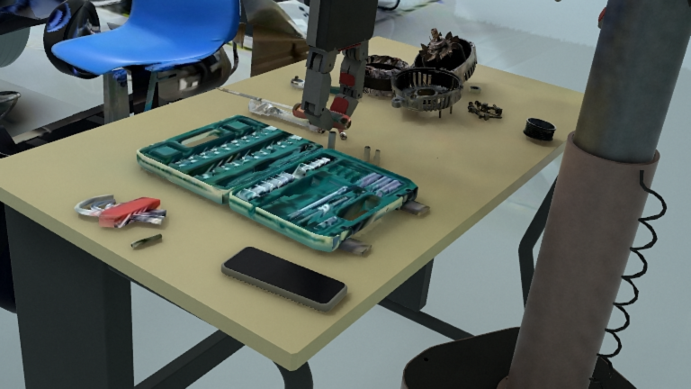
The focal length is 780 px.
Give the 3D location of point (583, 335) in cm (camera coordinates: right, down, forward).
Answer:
(44.1, 26.1, 144.0)

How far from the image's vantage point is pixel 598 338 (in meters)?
1.462

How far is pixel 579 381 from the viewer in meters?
1.498

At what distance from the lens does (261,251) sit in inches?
40.76

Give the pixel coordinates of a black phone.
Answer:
(255,272)

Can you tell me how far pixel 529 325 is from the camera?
1.496 meters

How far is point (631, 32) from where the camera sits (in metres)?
1.205

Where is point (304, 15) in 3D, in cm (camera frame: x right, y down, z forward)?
(-13.0, -56.9, 247.1)

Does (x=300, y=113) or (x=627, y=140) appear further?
(x=300, y=113)

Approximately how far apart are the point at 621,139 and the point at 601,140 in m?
0.031

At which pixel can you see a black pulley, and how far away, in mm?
[535, 126], 1496 mm

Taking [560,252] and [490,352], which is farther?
[490,352]

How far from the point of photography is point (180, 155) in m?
1.258

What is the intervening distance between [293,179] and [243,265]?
254 mm

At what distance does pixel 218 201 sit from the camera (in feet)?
3.792

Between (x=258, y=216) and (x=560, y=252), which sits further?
(x=560, y=252)

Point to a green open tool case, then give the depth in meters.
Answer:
(200, 168), 1.218 meters

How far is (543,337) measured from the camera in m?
1.468

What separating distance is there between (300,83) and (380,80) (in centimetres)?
16.8

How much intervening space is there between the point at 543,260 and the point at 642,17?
1.551ft
